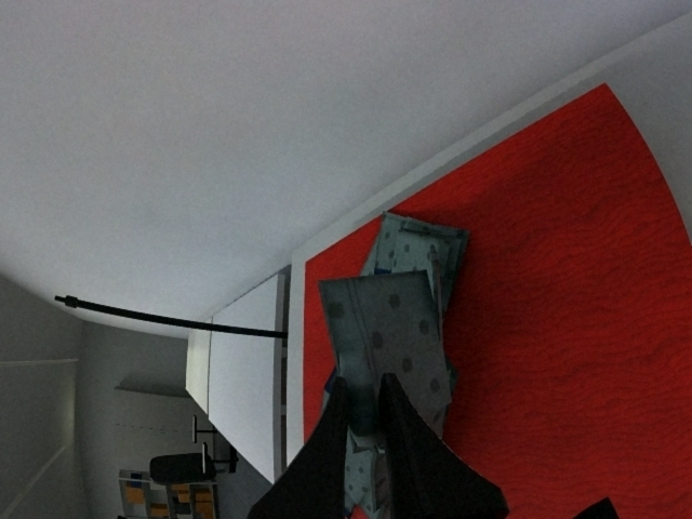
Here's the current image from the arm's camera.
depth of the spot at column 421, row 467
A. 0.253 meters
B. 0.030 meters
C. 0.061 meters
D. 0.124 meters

C. 0.061 meters

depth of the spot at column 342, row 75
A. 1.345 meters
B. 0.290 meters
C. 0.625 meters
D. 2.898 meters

B. 0.290 meters

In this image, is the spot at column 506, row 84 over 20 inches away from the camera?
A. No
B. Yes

A. No

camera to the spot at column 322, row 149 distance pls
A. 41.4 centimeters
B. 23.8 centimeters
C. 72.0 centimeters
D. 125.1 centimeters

A. 41.4 centimeters

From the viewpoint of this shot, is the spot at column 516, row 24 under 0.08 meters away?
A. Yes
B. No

B. No

